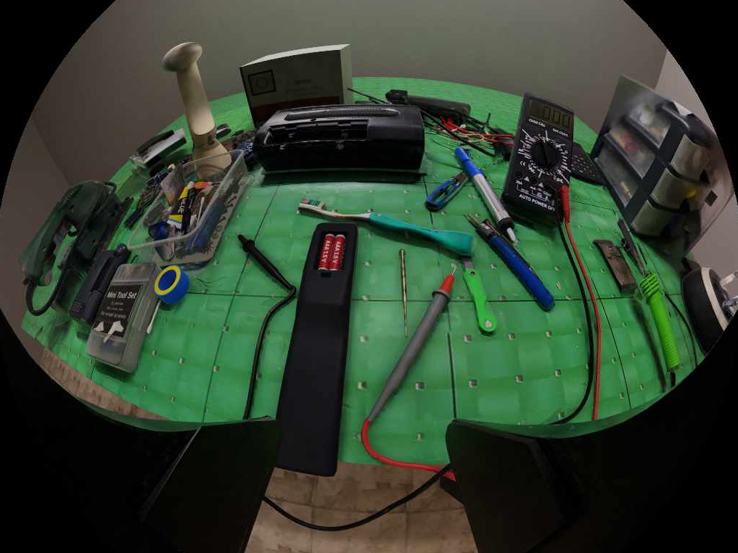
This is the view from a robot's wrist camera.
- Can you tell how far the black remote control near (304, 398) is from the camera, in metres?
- 0.162m
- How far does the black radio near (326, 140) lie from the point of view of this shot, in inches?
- 11.5in
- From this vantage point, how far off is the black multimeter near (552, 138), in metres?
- 0.247m
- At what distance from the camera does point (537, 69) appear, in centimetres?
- 59.7cm
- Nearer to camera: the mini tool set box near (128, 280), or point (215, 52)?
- The mini tool set box near (128, 280)
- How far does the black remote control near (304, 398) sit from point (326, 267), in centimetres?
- 11.2cm
